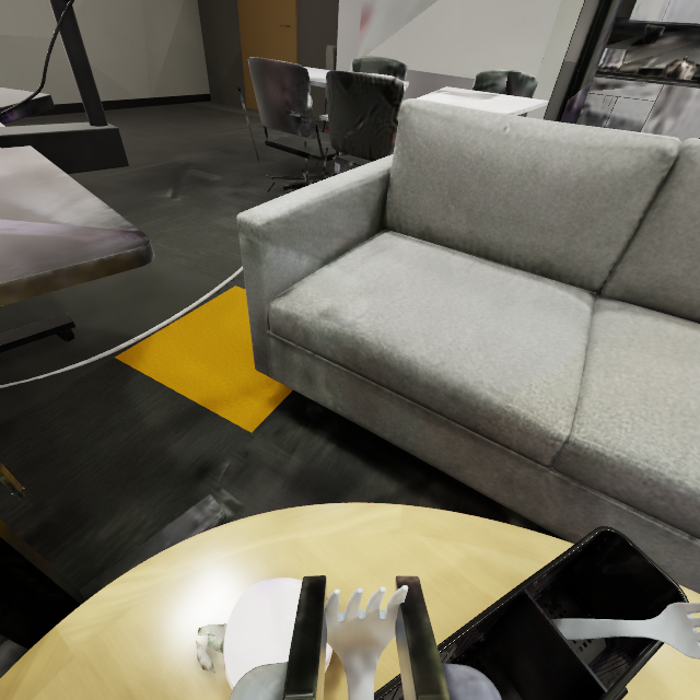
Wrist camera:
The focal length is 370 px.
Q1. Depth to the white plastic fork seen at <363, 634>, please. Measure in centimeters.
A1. About 12.0 centimeters.

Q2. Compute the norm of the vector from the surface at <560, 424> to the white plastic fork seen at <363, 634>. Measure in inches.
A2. About 25.7 inches.

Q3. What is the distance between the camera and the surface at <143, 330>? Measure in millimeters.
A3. About 1434 millimeters.

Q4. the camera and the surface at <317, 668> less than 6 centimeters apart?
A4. Nope.

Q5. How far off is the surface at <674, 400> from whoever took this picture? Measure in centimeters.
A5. About 69.3 centimeters.

